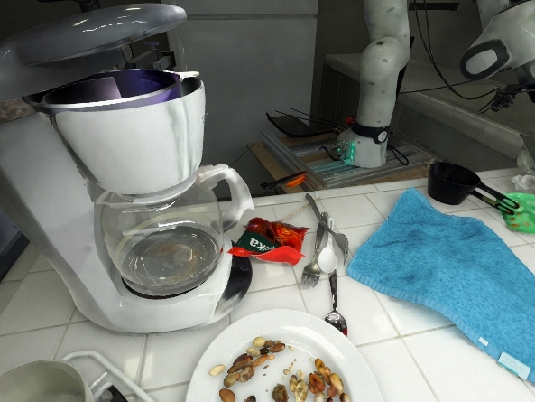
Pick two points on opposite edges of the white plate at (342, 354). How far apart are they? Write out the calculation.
True size ~ 20.5 cm
Opposite edges: (189, 383), (376, 383)
Size in pixels = 376 - 189 = 187 px
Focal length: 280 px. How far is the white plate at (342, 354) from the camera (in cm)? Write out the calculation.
Depth = focal length * true size / size in pixels = 280 * 20.5 / 187 = 30.7 cm
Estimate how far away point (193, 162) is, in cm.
28.8
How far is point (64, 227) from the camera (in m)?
0.26
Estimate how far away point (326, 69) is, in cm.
237.9
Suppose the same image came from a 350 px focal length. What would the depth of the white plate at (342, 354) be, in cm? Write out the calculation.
Depth = focal length * true size / size in pixels = 350 * 20.5 / 187 = 38.4 cm
